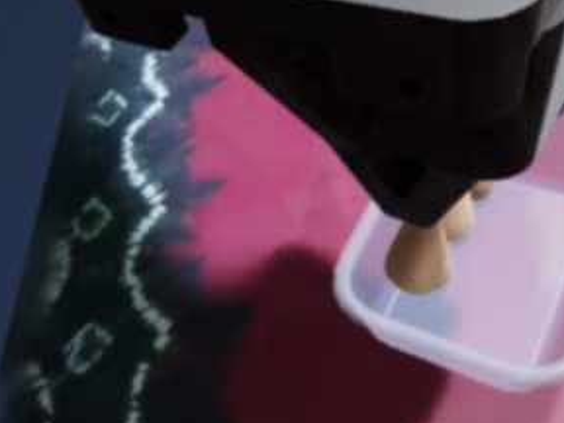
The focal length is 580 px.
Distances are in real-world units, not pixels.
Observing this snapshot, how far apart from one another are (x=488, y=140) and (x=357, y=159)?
7.5 centimetres

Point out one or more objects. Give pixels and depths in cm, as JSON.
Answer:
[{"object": "tan cone", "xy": [420, 273], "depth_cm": 17.4}]

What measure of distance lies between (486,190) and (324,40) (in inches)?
7.41

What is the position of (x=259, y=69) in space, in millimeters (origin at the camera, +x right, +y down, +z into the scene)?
(-5, -28, 120)

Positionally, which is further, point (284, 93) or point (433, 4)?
point (284, 93)

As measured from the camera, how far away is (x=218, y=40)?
115 millimetres

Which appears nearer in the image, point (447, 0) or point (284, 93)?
point (447, 0)

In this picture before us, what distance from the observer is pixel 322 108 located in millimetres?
131

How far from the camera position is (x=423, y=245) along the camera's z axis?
169mm

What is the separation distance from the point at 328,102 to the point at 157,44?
0.057 meters

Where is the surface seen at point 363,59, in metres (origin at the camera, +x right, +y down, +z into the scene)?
(0.008, -0.016, 0.064)

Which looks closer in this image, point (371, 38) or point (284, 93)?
point (371, 38)

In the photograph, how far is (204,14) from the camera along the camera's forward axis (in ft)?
0.236

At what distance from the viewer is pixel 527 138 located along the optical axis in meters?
0.072

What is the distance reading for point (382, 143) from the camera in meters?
0.082

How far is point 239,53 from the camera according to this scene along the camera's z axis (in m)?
0.116

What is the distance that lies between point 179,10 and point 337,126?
0.067 metres

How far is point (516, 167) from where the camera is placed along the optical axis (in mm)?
75
